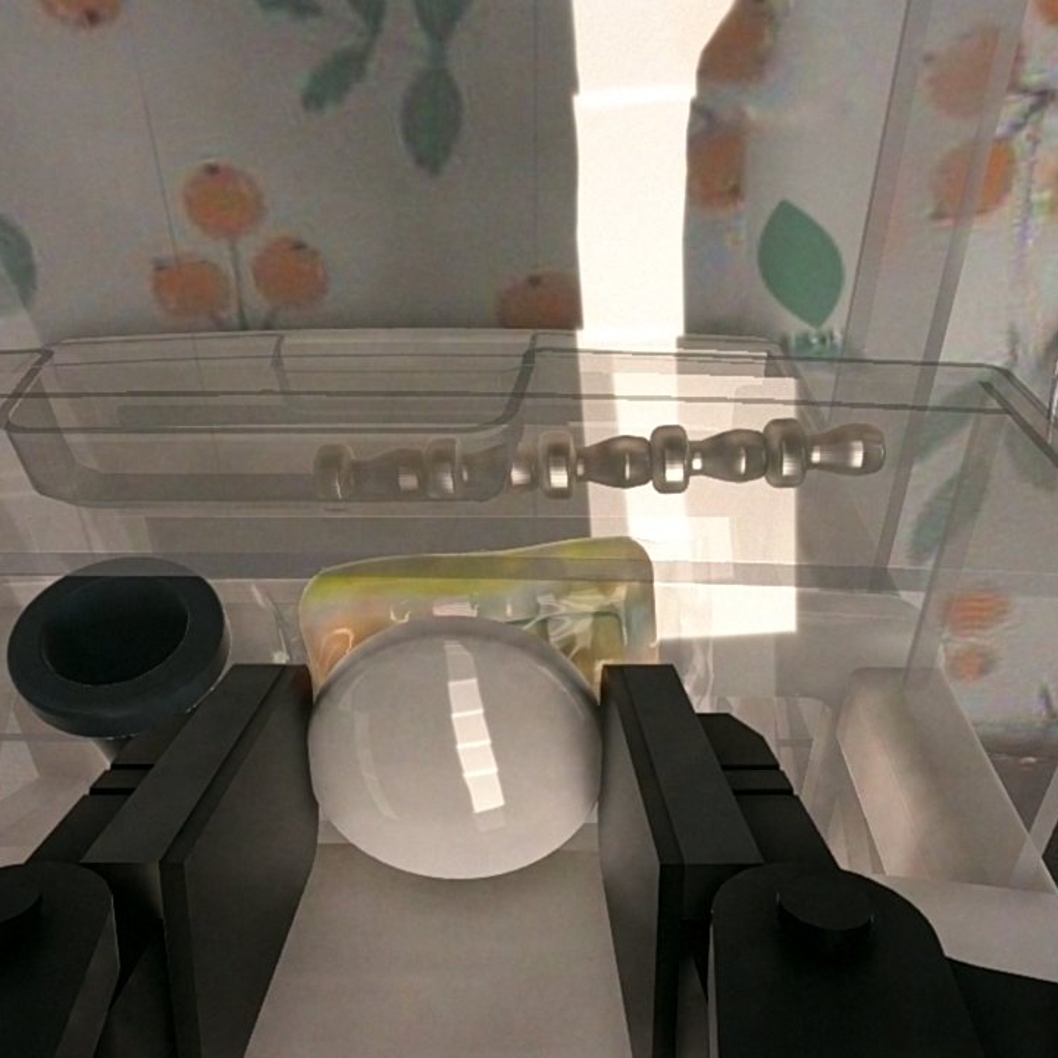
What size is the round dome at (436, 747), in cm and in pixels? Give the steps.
Real span ≈ 2.9 cm
Opposite edges: (308, 747), (602, 747)
Apparent span = 602 - 308 = 294 px
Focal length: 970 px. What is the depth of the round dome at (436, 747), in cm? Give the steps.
Depth = focal length · real span / apparent span = 970 · 2.9 / 294 = 9.6 cm
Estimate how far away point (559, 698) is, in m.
0.093
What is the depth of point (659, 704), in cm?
8.4
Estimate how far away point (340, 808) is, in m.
0.098
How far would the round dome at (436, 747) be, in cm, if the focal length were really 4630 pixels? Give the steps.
Depth = focal length · real span / apparent span = 4630 · 2.9 / 294 = 45.7 cm
